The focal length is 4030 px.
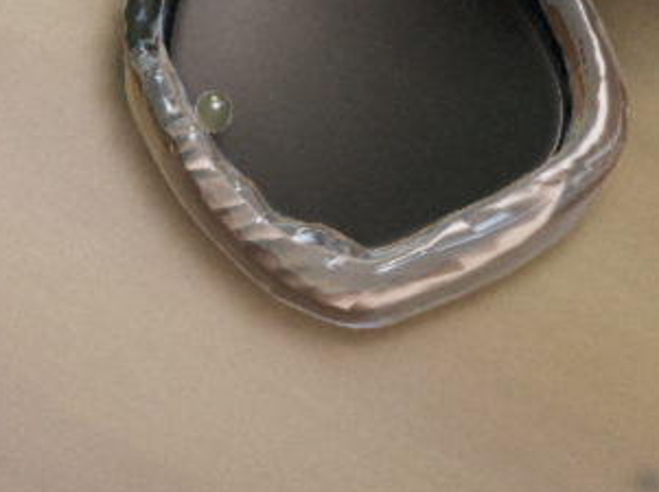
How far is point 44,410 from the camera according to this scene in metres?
0.56

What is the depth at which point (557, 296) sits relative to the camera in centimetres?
58.1

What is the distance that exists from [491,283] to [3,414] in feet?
0.24

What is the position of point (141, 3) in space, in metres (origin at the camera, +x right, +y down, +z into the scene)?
(-0.027, -0.035, 0.573)

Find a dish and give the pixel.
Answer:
(290, 97)

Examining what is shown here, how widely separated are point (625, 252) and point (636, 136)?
0.068ft

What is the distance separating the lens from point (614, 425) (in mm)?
571

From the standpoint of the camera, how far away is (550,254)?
58.5 cm

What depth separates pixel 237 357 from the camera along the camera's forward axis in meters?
0.57

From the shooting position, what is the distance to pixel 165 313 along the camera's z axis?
1.872ft

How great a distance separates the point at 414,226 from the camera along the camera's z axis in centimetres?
57.0

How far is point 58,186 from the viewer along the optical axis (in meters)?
0.58

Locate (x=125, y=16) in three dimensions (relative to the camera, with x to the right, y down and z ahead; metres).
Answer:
(-0.029, -0.033, 0.573)

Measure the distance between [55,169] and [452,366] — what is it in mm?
64
